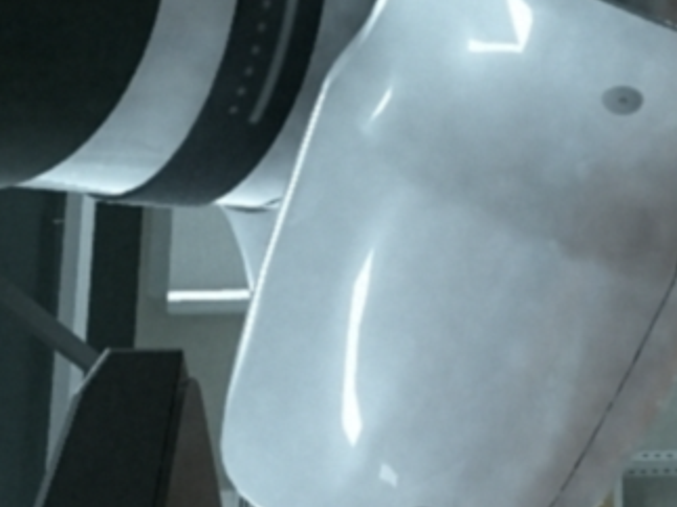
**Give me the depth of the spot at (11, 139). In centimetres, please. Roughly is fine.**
Its depth is about 31 centimetres.

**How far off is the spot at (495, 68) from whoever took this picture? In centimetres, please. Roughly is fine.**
I'd estimate 27 centimetres.

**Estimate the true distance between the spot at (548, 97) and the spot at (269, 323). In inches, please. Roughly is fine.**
roughly 3 inches

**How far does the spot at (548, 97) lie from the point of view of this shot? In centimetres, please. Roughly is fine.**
It's 27 centimetres away.

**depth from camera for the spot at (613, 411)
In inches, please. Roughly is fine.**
I'd estimate 12 inches.

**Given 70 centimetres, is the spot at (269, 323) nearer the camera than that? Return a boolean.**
true

